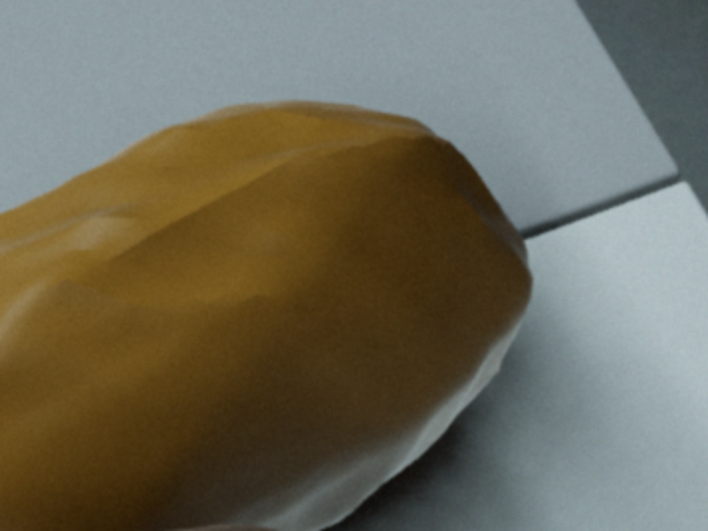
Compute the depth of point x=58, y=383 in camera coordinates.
30.5 cm
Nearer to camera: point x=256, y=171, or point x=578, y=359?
point x=256, y=171
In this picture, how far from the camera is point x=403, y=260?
32.9 cm
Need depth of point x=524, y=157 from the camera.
43.9 cm
